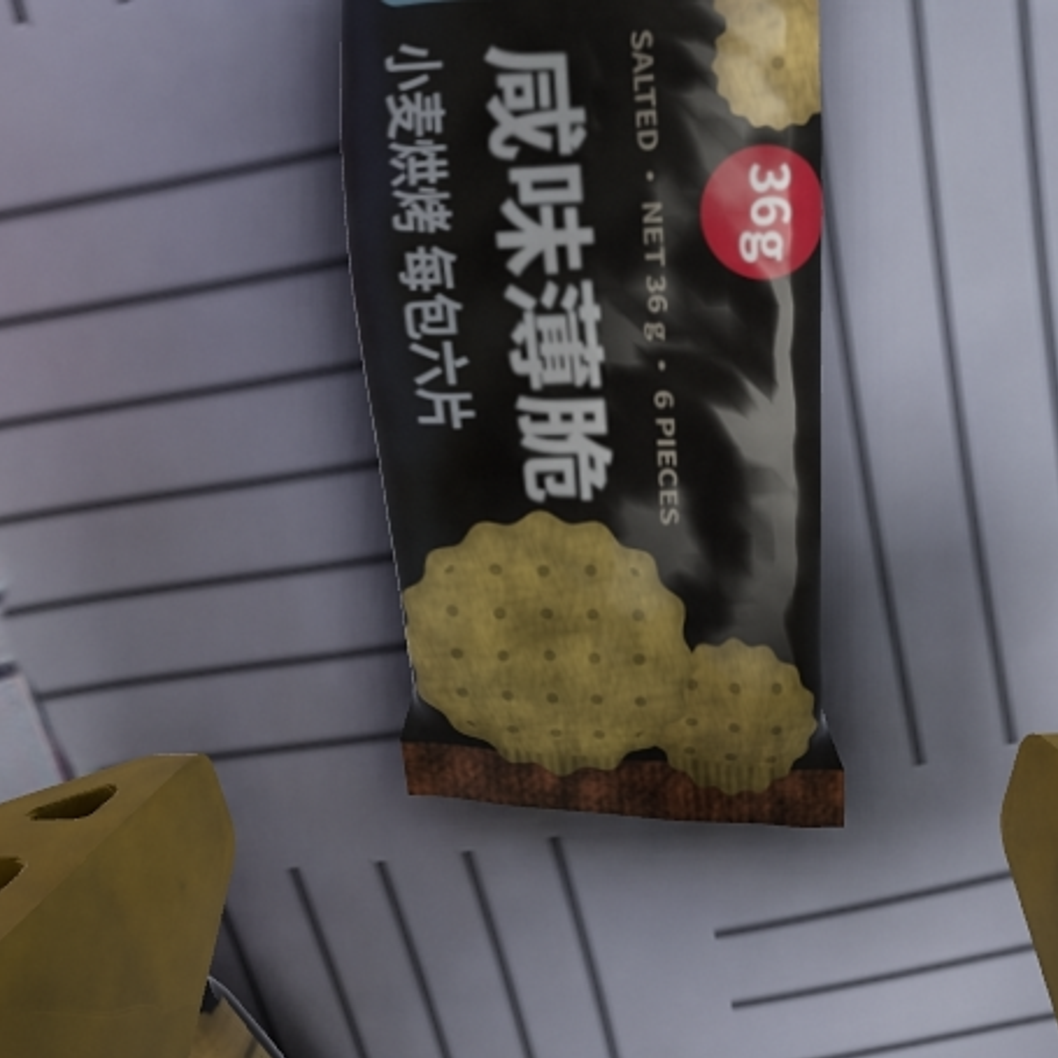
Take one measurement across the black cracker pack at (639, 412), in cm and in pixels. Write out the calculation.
Physical size ≈ 5.3 cm
Edge pixels: (372, 421), (820, 406)
Size in pixels = √((820 − 372)² + (421 − 406)²) = 448 px
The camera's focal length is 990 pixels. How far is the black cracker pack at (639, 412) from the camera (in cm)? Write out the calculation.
Depth = focal length × physical size / size in pixels = 990 × 5.3 / 448 = 11.7 cm
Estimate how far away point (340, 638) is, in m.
0.140
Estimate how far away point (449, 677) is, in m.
0.126
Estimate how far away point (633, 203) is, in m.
0.107
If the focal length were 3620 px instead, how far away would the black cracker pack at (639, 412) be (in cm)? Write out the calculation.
Depth = focal length × physical size / size in pixels = 3620 × 5.3 / 448 = 42.8 cm
